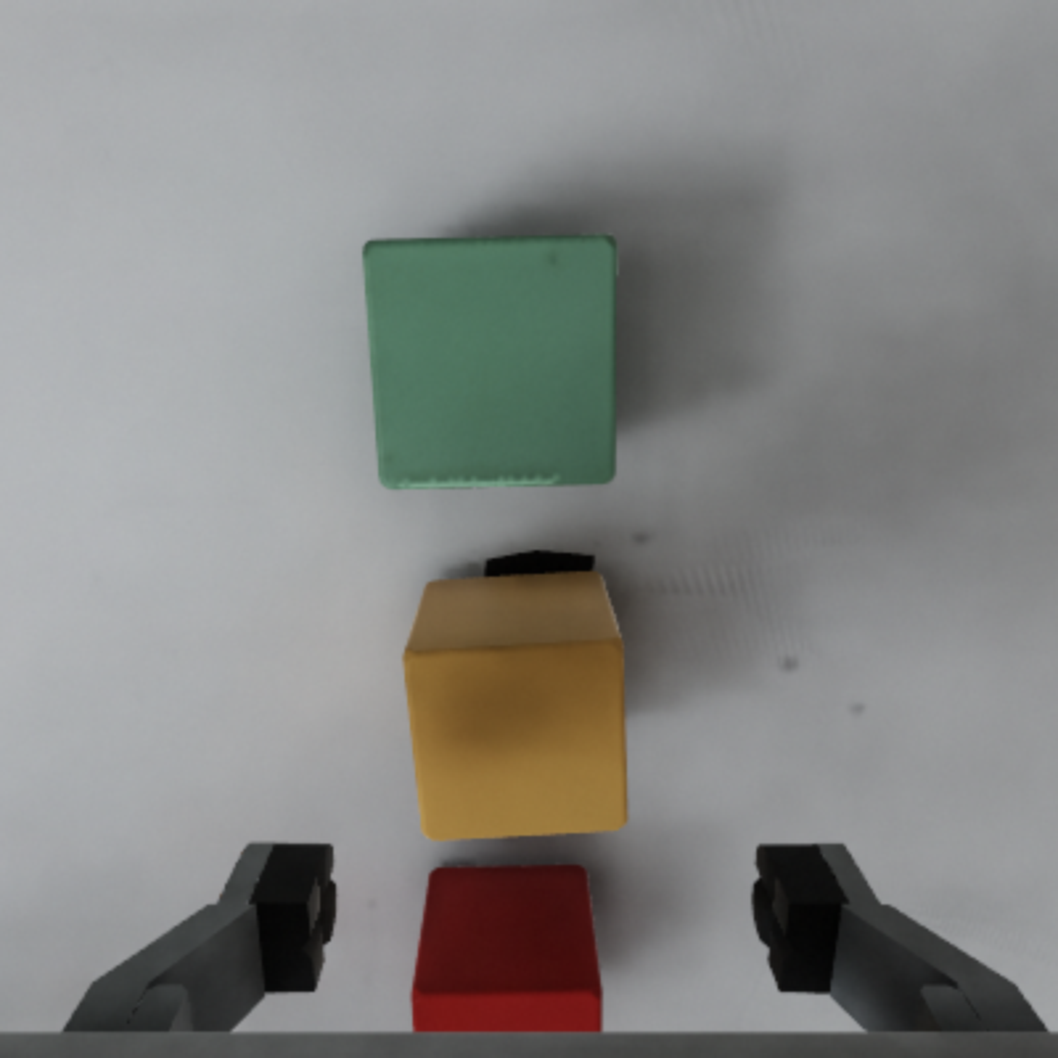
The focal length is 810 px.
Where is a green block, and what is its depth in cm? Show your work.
Pixel: (538, 313)
Edges: (490, 235), (496, 486)
Span in pixels = √((496 - 490)² + (486 - 235)²) = 251 px
True span ≈ 4.7 cm
Distance from the camera = focal length × true span / span in pixels = 810 × 4.7 / 251 = 15.2 cm
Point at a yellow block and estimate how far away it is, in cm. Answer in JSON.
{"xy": [485, 752], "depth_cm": 17.7}
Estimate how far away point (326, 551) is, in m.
0.21
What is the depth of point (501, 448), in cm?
15.8
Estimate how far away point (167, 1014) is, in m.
0.11
